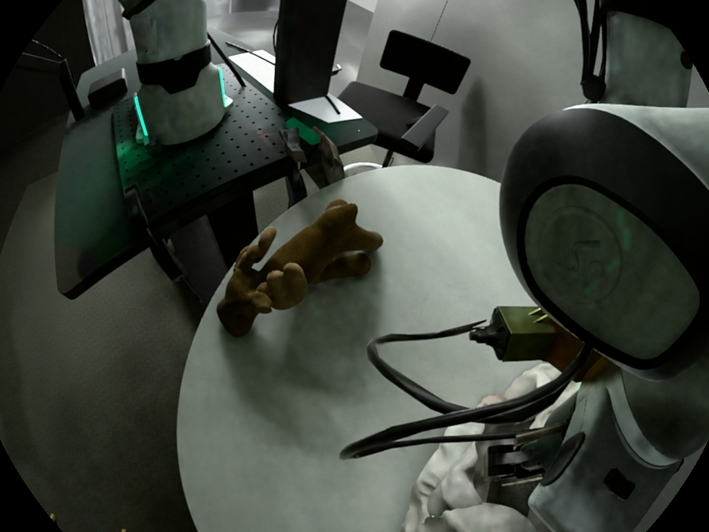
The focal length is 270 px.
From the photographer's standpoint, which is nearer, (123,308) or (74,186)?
(74,186)

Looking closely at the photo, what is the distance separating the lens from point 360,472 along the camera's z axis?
0.231 metres

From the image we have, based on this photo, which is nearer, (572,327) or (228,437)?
(572,327)

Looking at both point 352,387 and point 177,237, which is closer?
point 352,387

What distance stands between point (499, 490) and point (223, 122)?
2.152 ft

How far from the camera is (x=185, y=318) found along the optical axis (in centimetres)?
124.0

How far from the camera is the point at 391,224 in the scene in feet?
1.297

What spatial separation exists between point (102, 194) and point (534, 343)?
56.5 centimetres

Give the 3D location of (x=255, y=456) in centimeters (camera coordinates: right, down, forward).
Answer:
(-10.2, 19.6, 21.8)

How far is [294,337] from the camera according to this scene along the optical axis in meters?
0.290

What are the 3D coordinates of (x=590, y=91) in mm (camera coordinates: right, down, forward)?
(154, -114, 102)

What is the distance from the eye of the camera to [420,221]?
0.411m

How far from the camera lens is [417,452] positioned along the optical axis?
0.825 ft

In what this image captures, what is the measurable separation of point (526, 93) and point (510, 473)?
1175 millimetres

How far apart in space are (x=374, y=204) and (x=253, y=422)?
33.6 centimetres

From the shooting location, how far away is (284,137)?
382mm

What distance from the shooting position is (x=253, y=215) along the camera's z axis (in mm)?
451

